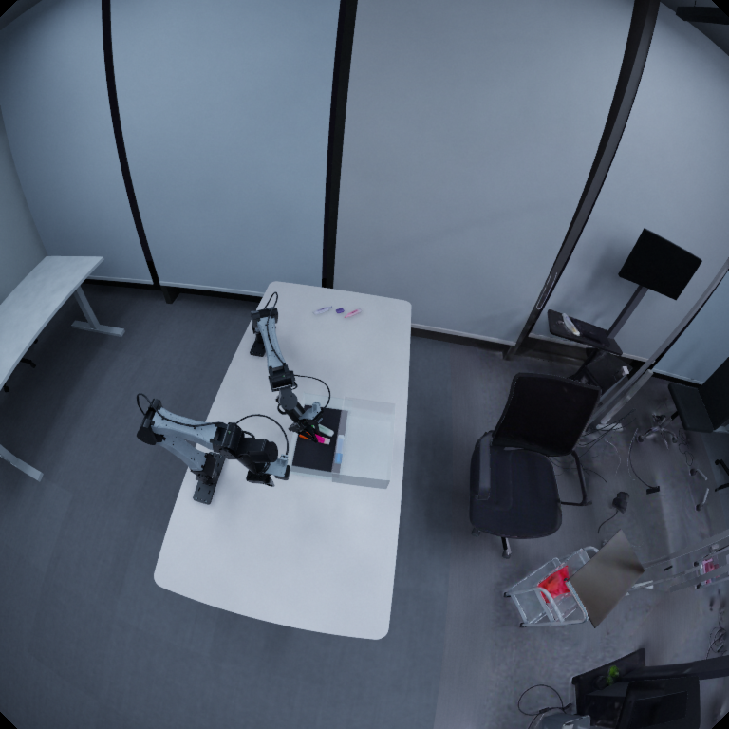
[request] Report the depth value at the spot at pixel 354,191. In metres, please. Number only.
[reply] 1.82
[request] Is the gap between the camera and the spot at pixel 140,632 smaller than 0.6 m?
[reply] nope
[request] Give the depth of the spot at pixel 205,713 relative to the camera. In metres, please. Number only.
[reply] 0.97
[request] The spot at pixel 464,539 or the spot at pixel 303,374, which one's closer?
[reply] spot at pixel 303,374
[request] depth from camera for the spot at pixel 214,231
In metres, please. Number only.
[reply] 2.11
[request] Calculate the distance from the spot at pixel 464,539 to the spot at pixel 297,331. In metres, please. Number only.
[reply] 1.49
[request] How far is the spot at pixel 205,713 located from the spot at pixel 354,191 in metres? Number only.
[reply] 2.98
